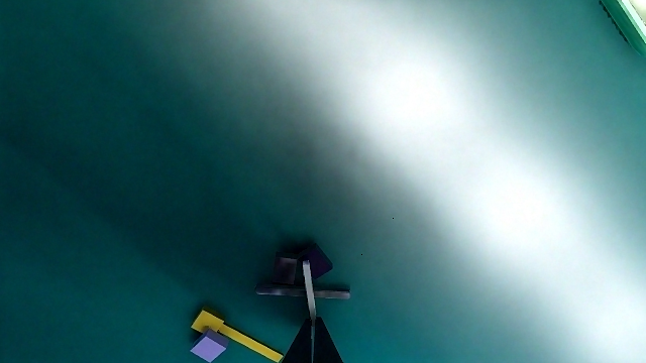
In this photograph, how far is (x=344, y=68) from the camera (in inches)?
5.54

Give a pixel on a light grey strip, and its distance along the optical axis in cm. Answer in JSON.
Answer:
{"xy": [307, 269], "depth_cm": 15.4}

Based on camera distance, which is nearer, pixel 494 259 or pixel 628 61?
pixel 628 61

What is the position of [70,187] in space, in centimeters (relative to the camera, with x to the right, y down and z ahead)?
(-6.7, 0.1, 15.2)

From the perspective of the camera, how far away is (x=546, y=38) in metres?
0.138

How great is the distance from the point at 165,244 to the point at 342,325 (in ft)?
0.184

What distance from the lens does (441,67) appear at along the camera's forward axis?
0.141 m

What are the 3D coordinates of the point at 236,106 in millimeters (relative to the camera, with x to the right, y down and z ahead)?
(-22, -19, 144)

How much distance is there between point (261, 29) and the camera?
5.41 inches

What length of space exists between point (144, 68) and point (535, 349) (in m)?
0.136

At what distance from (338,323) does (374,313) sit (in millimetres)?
11

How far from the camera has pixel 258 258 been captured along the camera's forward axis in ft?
0.526

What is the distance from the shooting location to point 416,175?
5.95 inches

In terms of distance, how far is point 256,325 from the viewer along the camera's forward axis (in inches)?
6.63

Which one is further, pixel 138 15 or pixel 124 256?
pixel 124 256

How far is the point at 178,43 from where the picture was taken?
139 millimetres

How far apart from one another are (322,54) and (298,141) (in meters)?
0.023
